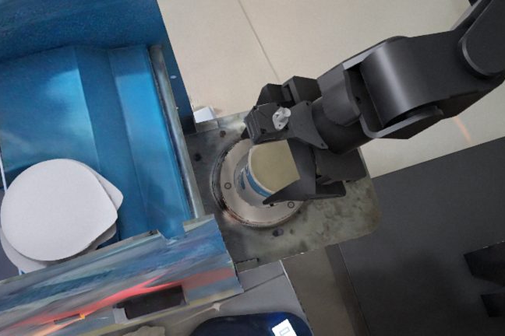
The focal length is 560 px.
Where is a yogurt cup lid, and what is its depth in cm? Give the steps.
Pixel: (50, 201)
Opposite edges: (7, 239), (97, 180)
Size in the image = sqrt((97 - 7)**2 + (239 - 180)**2) = 108 px
Actual size ~ 7.5 cm
Distance from the camera = focal length * actual size / size in the image = 560 * 7.5 / 108 = 38.9 cm
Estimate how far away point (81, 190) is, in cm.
41.5
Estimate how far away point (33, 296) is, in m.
0.351
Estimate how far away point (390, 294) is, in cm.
124.8
